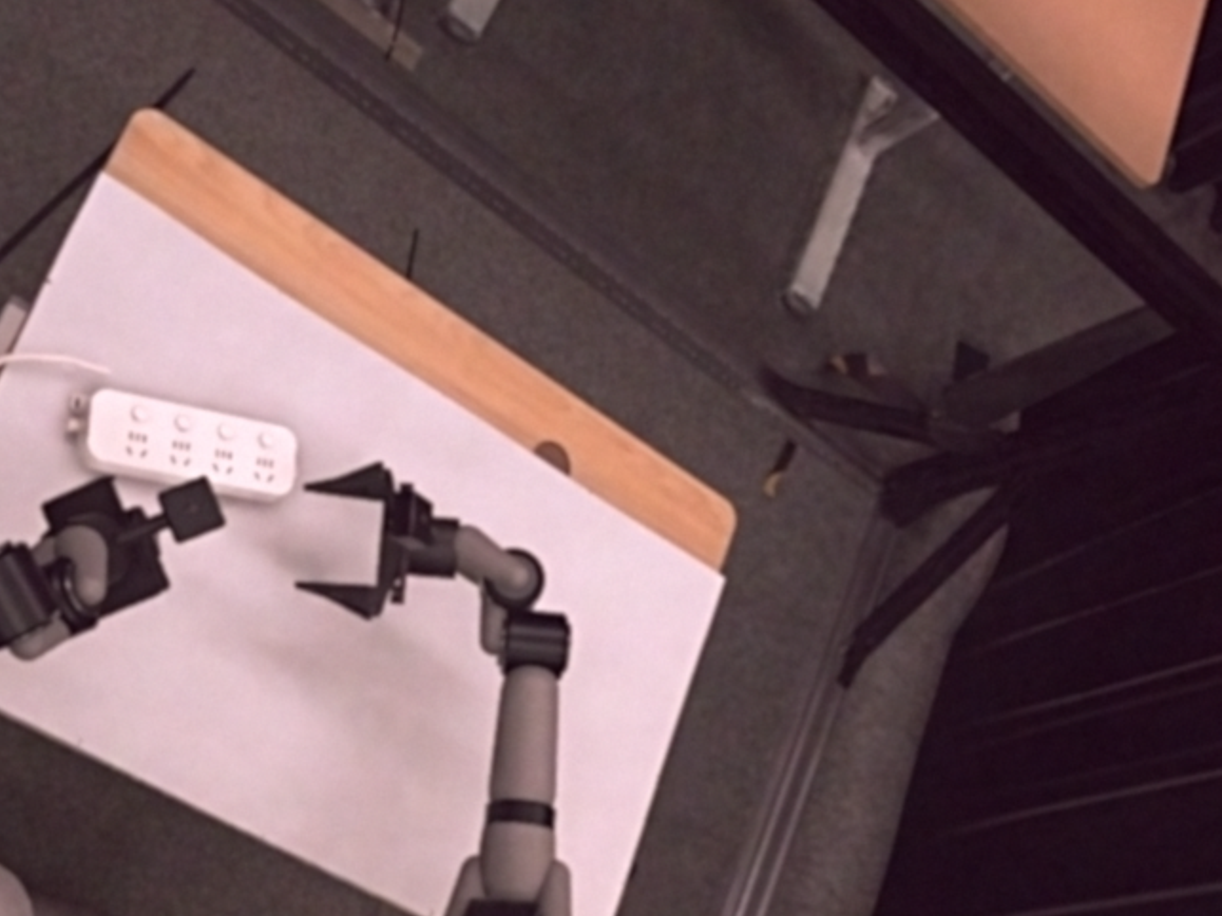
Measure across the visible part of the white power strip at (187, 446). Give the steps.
Physical size ≈ 22.1 cm
Endpoints: (66, 422), (296, 468)
Size in the image = √((296 − 66)² + (468 − 422)²) = 235 px
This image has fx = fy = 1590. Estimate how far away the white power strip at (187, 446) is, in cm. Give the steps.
Distance from the camera = focal length × physical size ÷ size in the image = 1590 × 22.1 ÷ 235 = 149.5 cm
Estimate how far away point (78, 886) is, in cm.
206.3
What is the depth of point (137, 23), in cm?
224.0
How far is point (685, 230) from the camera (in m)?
2.702
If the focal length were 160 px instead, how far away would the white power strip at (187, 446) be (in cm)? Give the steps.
Distance from the camera = focal length × physical size ÷ size in the image = 160 × 22.1 ÷ 235 = 15.0 cm
